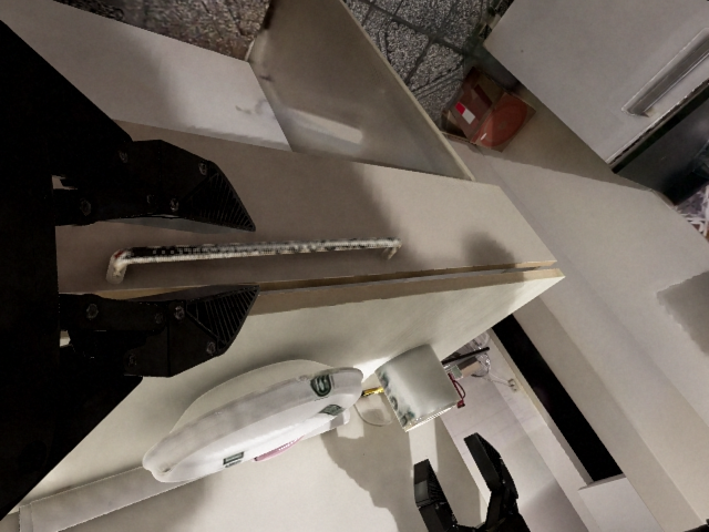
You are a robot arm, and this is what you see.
Along the camera's viewing axis, the reddish-brown box near (476, 115) is 66.3 inches out.
Along the camera's viewing axis, pixel (501, 93) is 62.4 inches out.
Along the camera's viewing axis, pixel (12, 232) is 2.6 inches out.
Along the camera's viewing axis, pixel (668, 208) is 56.7 inches out.
Along the camera's viewing axis, pixel (102, 105) is 31.5 inches out.
Along the camera's viewing axis, pixel (232, 214) is 7.0 inches out.
The range from the camera to pixel (130, 340) is 4.7 inches.
Pixel (615, 333) sits 59.6 inches from the camera.
